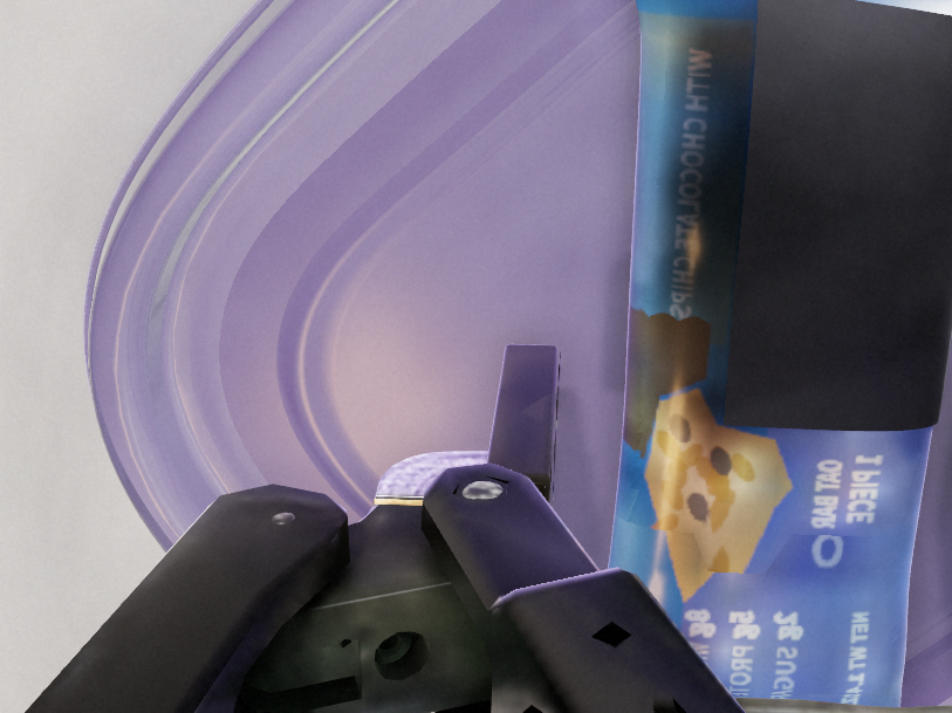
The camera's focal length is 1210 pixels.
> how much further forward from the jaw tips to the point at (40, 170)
0.4 inches
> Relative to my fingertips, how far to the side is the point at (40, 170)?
left: 3.9 inches
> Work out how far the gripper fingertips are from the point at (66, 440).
4.1 inches
